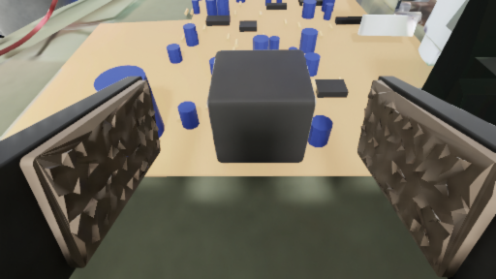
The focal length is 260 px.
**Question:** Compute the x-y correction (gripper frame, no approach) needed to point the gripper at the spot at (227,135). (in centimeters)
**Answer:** Left 1.3 cm, down 2.1 cm.

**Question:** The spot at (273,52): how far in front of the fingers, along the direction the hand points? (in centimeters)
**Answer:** 5.6 cm.

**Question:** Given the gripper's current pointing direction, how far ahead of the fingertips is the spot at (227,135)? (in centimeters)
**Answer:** 2.8 cm.

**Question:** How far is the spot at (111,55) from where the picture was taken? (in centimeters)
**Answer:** 21.0 cm.

